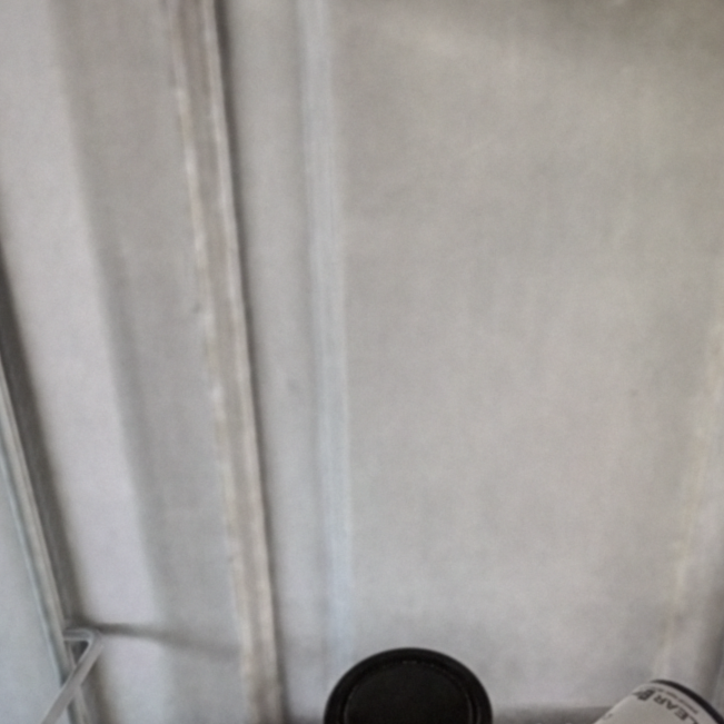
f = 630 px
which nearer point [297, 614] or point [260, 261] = point [260, 261]
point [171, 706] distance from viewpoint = 11.0 inches
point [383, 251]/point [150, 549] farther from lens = point [150, 549]
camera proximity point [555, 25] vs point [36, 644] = point [555, 25]
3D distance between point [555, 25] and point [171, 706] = 11.7 inches
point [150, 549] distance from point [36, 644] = 2.7 inches
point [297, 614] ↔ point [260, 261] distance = 5.9 inches
